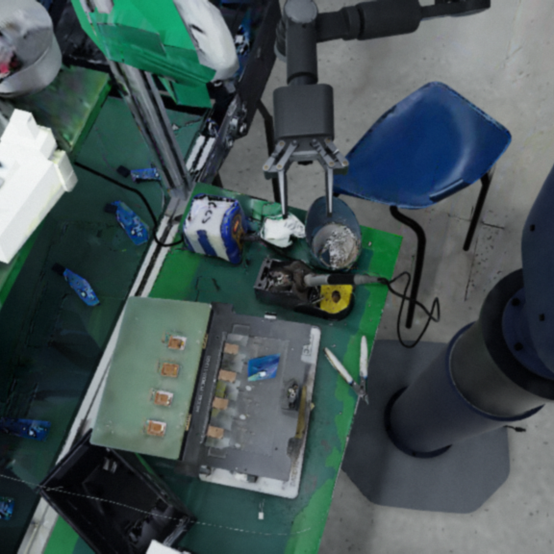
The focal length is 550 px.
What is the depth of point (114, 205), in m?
1.14
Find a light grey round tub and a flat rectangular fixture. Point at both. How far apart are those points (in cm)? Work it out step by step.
Light grey round tub: pixel (14, 32), depth ≈ 76.6 cm
Flat rectangular fixture: pixel (254, 424), depth ≈ 85.1 cm
Difference in the image plane ≈ 66.6 cm
Depth difference = 85.1 - 76.6 = 8.5 cm
Total distance = sqrt(difference in the image plane^2 + depth difference^2) = sqrt(66.6^2 + 8.5^2) = 67.1 cm
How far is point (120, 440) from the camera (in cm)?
84.1
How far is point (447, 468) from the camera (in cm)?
157.2
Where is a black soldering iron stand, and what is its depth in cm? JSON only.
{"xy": [280, 288], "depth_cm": 104.2}
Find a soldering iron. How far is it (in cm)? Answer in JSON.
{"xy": [312, 281], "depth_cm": 93.5}
